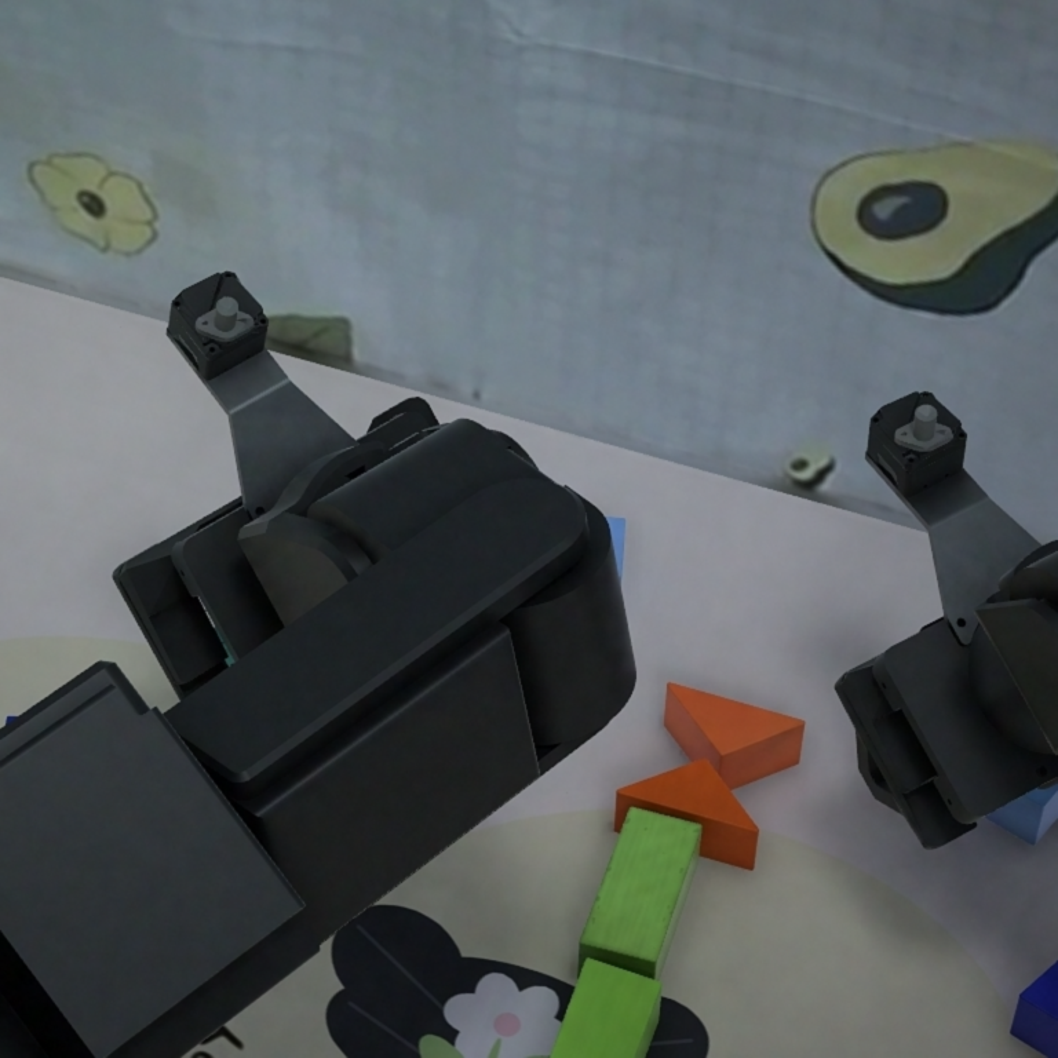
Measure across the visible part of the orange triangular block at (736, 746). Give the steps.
Real size ≈ 5.3 cm
Edges: (664, 725), (798, 764)
Apparent size = √((798 - 664)² + (764 - 725)²) = 140 px
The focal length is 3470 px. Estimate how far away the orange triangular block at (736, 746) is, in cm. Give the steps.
Distance from the camera = focal length × real size / apparent size = 3470 × 5.3 / 140 = 131.4 cm
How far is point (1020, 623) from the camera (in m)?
1.101
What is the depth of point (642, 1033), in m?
1.202
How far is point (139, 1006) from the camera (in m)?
0.960
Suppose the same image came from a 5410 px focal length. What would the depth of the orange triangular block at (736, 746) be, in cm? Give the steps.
Distance from the camera = focal length × real size / apparent size = 5410 × 5.3 / 140 = 204.8 cm
